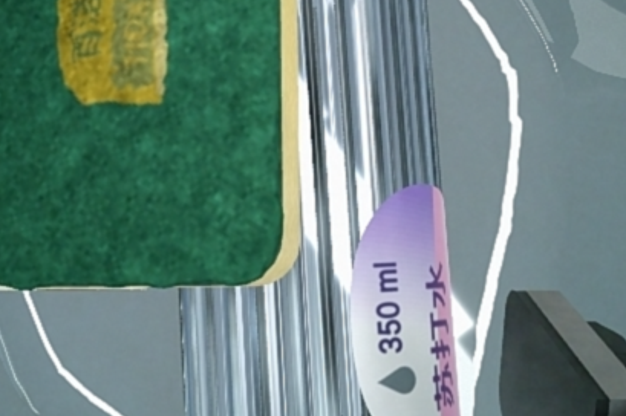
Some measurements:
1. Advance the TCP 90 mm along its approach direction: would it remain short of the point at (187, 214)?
no
